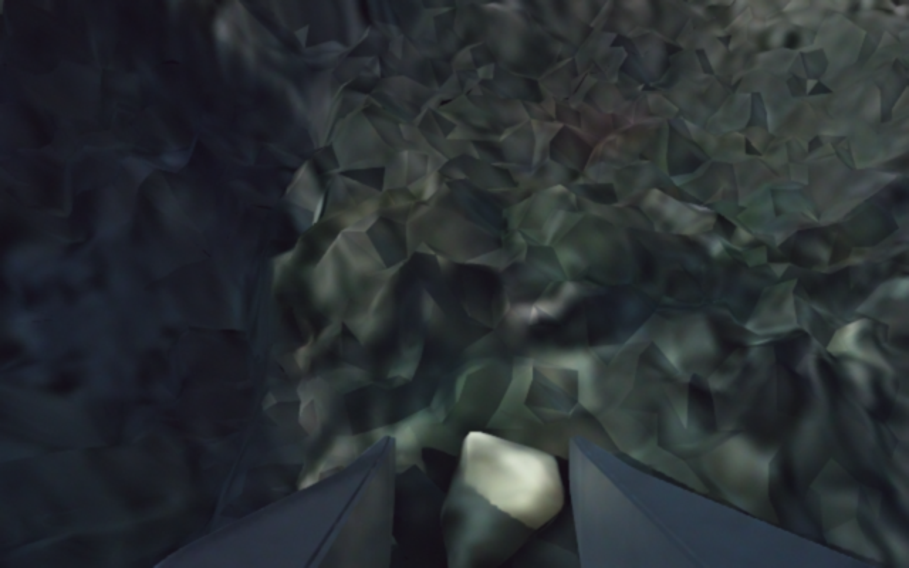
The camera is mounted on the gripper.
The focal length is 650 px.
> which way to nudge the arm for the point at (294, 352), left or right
left
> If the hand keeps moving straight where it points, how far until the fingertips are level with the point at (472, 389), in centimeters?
1.3 centimeters
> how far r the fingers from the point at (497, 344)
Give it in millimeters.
37 millimeters
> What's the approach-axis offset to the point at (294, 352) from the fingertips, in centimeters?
3.2 centimeters
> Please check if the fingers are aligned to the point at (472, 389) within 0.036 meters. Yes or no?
yes
